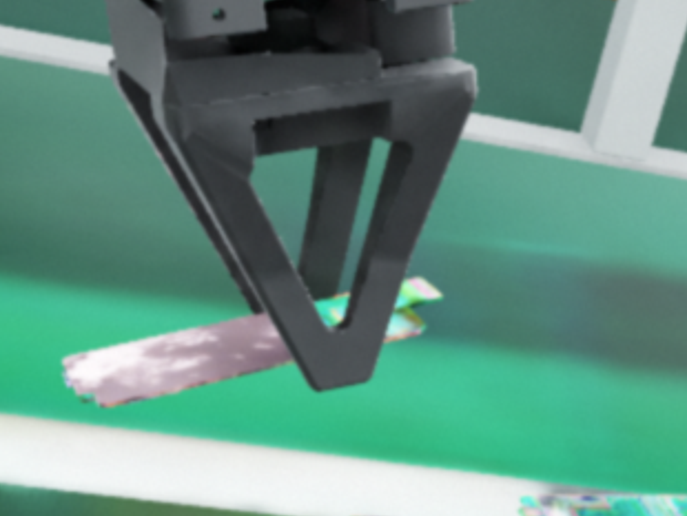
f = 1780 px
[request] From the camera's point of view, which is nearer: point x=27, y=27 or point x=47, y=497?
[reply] point x=47, y=497
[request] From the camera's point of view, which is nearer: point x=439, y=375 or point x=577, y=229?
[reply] point x=439, y=375
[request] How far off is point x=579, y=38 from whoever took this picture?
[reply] 134.1 centimetres
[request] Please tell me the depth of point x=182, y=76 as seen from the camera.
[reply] 37.0 centimetres
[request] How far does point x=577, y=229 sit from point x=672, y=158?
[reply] 17.1 centimetres
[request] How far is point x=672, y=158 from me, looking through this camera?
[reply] 111.7 centimetres
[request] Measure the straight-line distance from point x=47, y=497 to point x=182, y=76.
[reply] 27.5 centimetres
